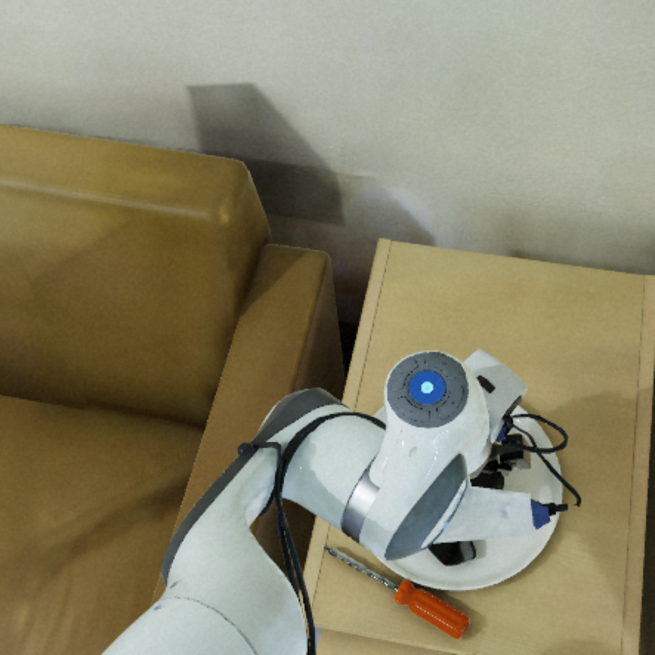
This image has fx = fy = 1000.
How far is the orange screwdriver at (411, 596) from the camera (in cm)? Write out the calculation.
True span ≈ 18.3 cm
Opposite edges: (331, 547), (465, 629)
Span in pixels = sqrt((465 - 331)^2 + (629 - 547)^2) = 157 px
Distance from the camera = focal length * true span / span in pixels = 1000 * 18.3 / 157 = 116.6 cm
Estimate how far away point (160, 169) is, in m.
1.354
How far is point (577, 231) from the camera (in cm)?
164.4
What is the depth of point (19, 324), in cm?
151.1
